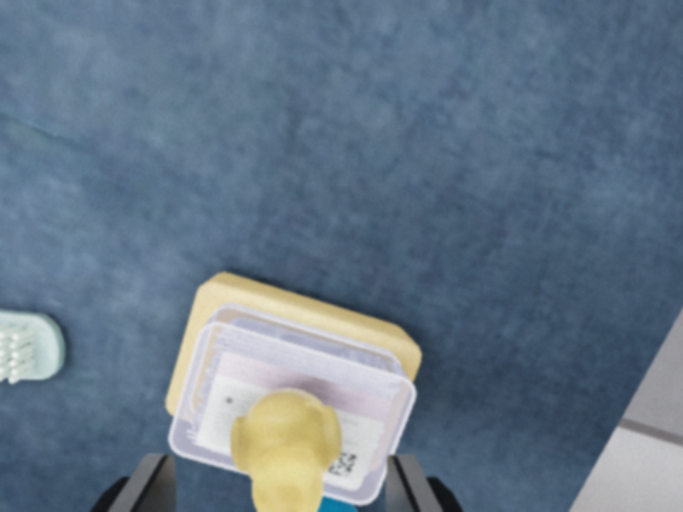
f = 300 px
Please tell me the depth of the yellow sponge at 359,324 as seen from the camera. Reply in plain English.
=> About 14.7 centimeters.
Check which of the yellow duck at 281,433 and point 125,171 is farther from the camera. Reply in plain English.
=> It would be point 125,171.
Which of the two, point 450,478 or point 454,0, is further from the camera? Reply in plain English.
=> It would be point 450,478.
